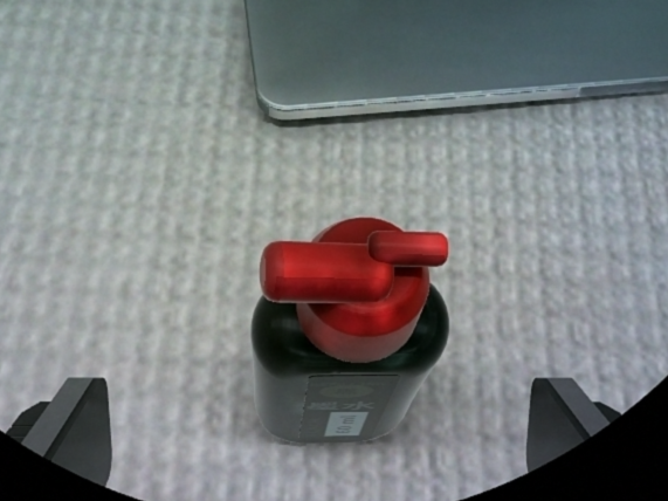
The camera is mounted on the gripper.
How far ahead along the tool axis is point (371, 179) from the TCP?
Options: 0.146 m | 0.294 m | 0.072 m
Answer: 0.146 m
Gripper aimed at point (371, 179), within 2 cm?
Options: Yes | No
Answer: No
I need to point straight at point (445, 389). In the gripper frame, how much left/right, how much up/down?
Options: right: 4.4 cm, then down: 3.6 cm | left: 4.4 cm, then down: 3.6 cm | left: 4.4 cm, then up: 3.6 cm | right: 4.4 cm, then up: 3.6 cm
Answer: right: 4.4 cm, then down: 3.6 cm
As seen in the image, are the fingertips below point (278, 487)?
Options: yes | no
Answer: no
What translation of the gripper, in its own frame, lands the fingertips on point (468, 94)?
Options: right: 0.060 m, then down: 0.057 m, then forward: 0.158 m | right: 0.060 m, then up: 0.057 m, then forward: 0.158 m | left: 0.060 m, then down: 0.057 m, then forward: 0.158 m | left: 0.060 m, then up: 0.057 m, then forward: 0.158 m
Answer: right: 0.060 m, then up: 0.057 m, then forward: 0.158 m
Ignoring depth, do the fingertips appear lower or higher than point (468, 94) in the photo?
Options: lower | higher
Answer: lower
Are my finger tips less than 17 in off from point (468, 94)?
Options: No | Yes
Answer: Yes
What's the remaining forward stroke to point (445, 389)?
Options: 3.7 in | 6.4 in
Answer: 3.7 in
